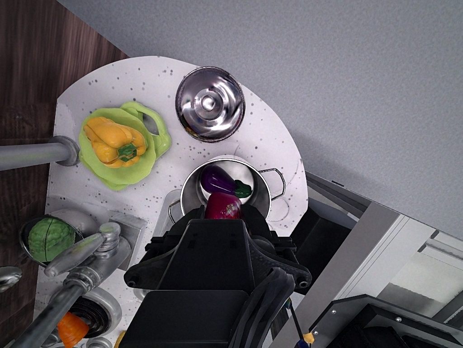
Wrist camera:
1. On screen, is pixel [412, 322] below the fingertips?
yes
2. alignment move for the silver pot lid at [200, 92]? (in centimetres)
left by 2.9 / up by 12.8
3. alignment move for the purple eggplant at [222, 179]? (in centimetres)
left by 0.4 / up by 2.2
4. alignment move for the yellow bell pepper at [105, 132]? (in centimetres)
left by 11.4 / up by 8.0
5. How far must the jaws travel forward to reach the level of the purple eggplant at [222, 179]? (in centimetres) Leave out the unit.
5.3
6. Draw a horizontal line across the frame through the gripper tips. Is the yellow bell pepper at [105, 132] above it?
yes
